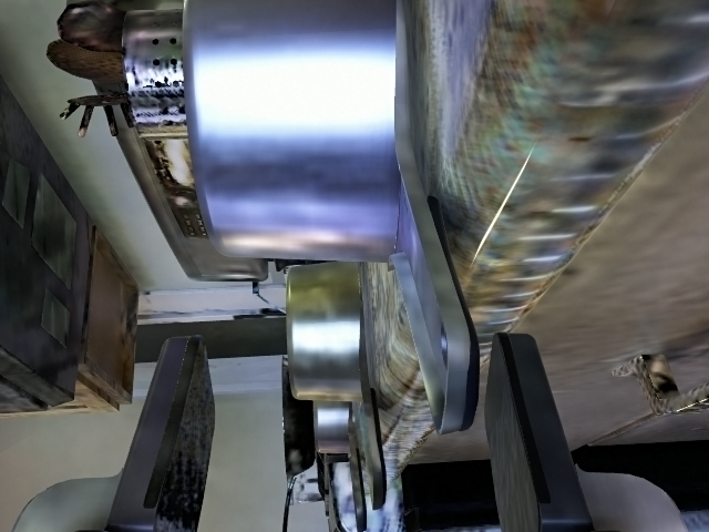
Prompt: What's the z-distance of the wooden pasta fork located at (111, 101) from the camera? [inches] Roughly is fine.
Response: Roughly 29 in from the viewpoint.

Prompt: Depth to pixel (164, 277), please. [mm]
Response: The camera is 1818 mm from pixel (164, 277).

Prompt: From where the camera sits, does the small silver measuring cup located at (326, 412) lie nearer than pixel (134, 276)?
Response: yes

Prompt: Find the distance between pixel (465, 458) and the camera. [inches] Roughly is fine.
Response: That's 21 in.

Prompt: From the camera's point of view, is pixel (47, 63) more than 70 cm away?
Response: yes

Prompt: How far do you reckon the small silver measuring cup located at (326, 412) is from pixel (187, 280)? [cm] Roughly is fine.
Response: Looks like 144 cm.

